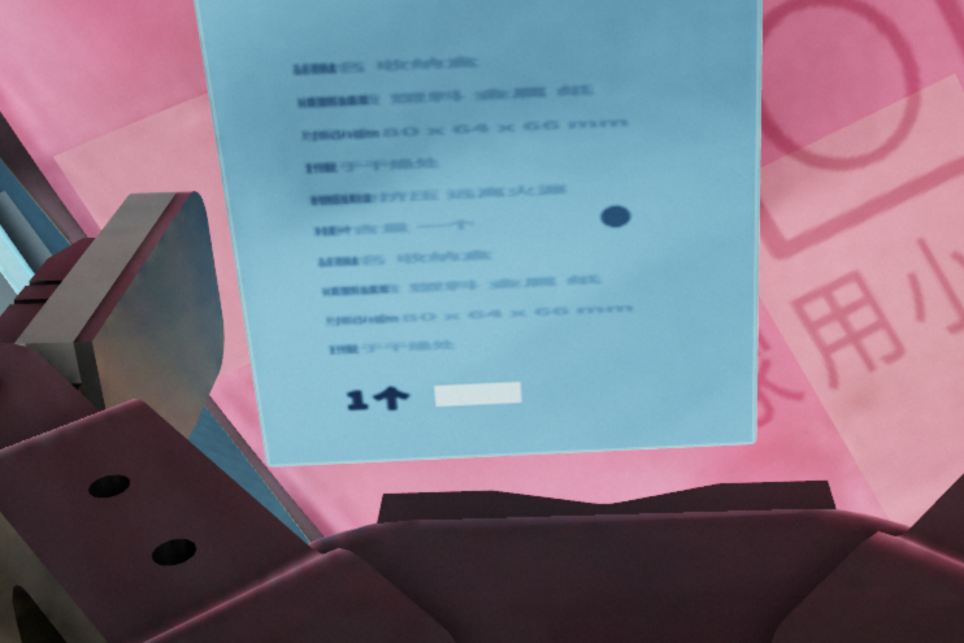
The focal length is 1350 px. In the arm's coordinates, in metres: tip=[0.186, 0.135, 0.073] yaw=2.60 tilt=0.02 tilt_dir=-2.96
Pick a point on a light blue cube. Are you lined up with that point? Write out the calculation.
Light blue cube: pixel (545, 207)
Where the gripper would land: (587, 172)
Offset right in the picture: about -0.005 m
Offset up in the picture: about -0.005 m
Picture right, in the arm's axes = (cos(yaw), sin(yaw)) = (cos(2.60), sin(2.60)) = (-0.857, 0.516)
Picture up, in the arm's axes = (-sin(yaw), cos(yaw)) = (-0.516, -0.857)
Move = offset right * picture right + offset up * picture up = -0.005 * (-0.857, 0.516) + (-0.005) * (-0.516, -0.857) = (0.007, 0.002) m
Target = tip + move = (0.186, 0.135) + (0.007, 0.002) = (0.193, 0.137) m
Length of the move = sqrt(0.007^2 + 0.002^2) = 0.007 m
Lined up (within 0.02 m)? 0.007 < 0.02, so yes
